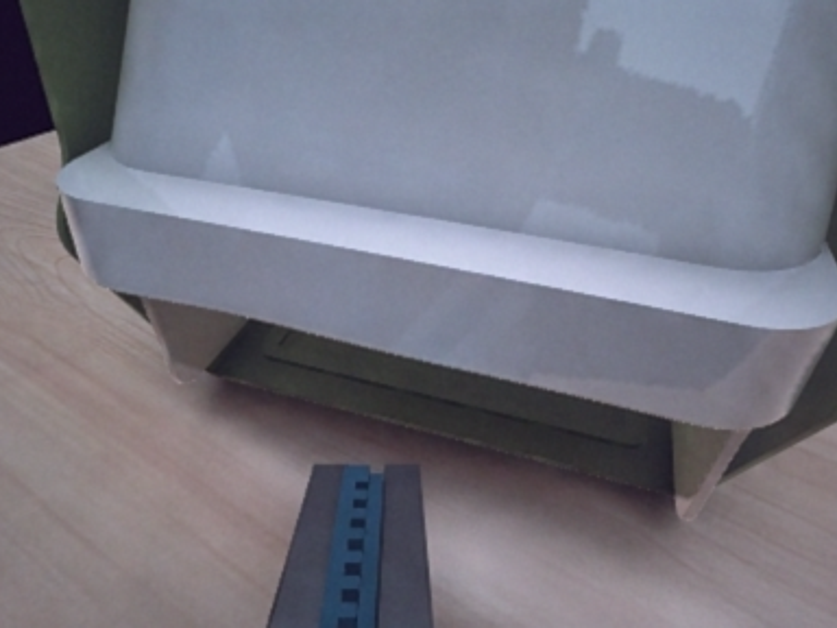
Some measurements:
1. How far ahead, along the approach direction, is pixel (177, 469) from the gripper fingers? (Unit: centimeters) Format: JSON
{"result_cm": 5.1}
2. how far left or right do the fingers have to go to be in line with pixel (177, 469)
(Unit: centimeters) Format: JSON Count right as positive.
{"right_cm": -5.5}
3. In the left-right direction, how far is pixel (352, 389) from the fingers? (Unit: centimeters) Format: JSON Count right as positive.
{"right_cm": -1.0}
